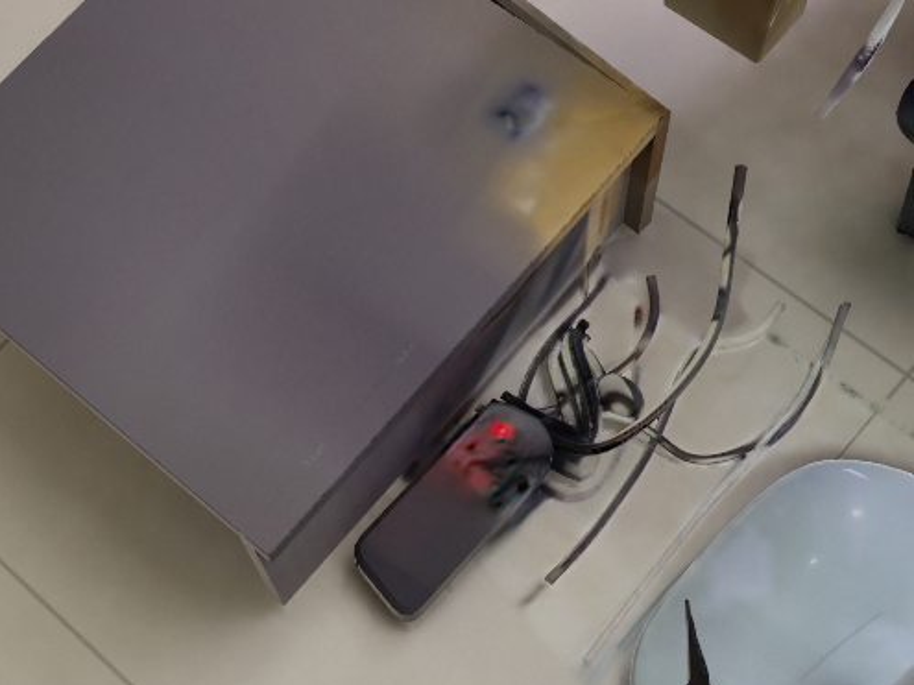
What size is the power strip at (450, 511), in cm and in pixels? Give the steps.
Actual size ≈ 19.2 cm
Edge pixels: (375, 591), (539, 418)
Apparent size = √((539 - 375)² + (591 - 418)²) = 238 px
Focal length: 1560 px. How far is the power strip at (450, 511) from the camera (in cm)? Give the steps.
Depth = focal length · actual size / apparent size = 1560 · 19.2 / 238 = 125.8 cm
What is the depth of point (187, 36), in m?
1.24
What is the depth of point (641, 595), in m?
1.24
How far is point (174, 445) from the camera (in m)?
1.12
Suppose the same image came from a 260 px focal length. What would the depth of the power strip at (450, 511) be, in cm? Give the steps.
Depth = focal length · actual size / apparent size = 260 · 19.2 / 238 = 21.0 cm
